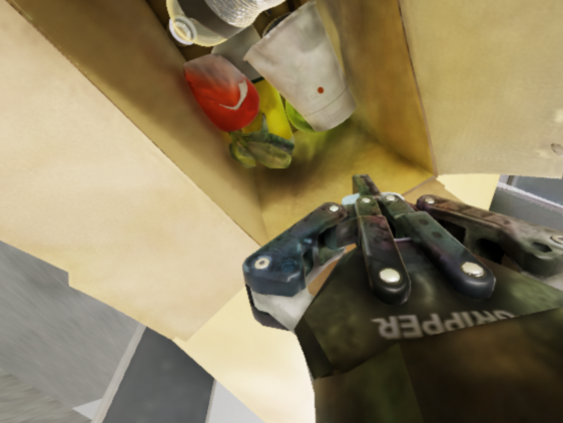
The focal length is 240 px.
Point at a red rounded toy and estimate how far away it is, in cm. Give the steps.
Pixel: (221, 107)
Edge pixels: (199, 57), (274, 168)
Apparent size = sqrt((274 - 199)^2 + (168 - 57)^2) = 134 px
Actual size: about 13.8 cm
Depth = focal length * actual size / apparent size = 240 * 13.8 / 134 = 24.7 cm
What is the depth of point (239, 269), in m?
0.188
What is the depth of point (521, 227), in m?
0.096
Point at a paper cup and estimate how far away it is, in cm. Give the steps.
Pixel: (322, 98)
Edge pixels: (276, 26), (350, 114)
Apparent size = sqrt((350 - 276)^2 + (114 - 26)^2) = 115 px
Actual size: about 10.9 cm
Depth = focal length * actual size / apparent size = 240 * 10.9 / 115 = 22.7 cm
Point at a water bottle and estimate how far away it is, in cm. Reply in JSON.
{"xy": [218, 1], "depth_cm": 19.3}
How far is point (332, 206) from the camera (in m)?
0.122
